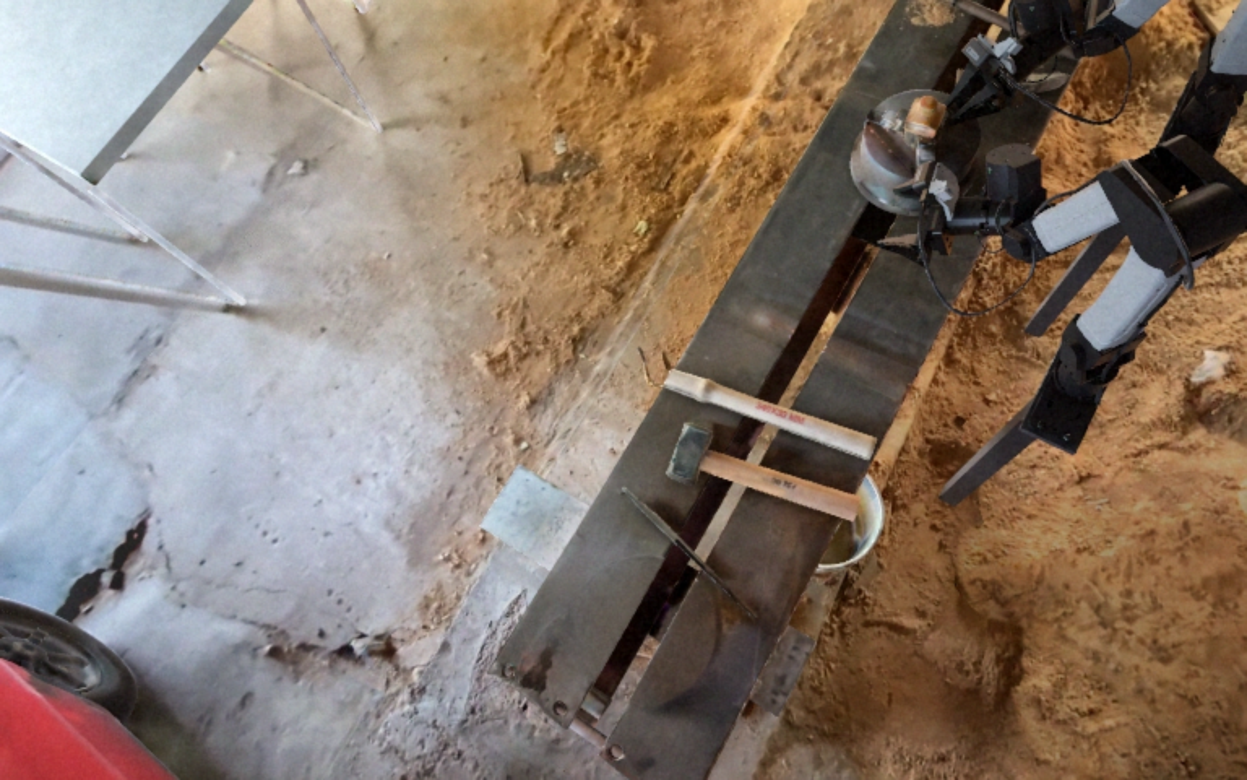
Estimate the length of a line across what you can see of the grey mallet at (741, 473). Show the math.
True size ≈ 28.0 cm
Opposite edges: (675, 448), (855, 516)
Size in pixels = √((855 - 675)² + (516 - 448)²) = 192 px
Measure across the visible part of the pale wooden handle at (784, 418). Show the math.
True size ≈ 33.2 cm
Opposite edges: (667, 377), (873, 449)
Size in pixels = √((873 - 667)² + (449 - 377)²) = 218 px
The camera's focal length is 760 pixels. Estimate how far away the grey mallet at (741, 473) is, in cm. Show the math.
Depth = focal length · true size / size in pixels = 760 · 28.0 / 192 = 110.8 cm
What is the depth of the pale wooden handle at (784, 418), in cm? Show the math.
Depth = focal length · true size / size in pixels = 760 · 33.2 / 218 = 115.7 cm
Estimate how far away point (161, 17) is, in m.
2.025
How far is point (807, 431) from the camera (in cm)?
115.3
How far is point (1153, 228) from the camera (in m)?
0.785
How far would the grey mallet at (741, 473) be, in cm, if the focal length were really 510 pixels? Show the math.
Depth = focal length · true size / size in pixels = 510 · 28.0 / 192 = 74.4 cm
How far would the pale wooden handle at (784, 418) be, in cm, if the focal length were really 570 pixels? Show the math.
Depth = focal length · true size / size in pixels = 570 · 33.2 / 218 = 86.8 cm
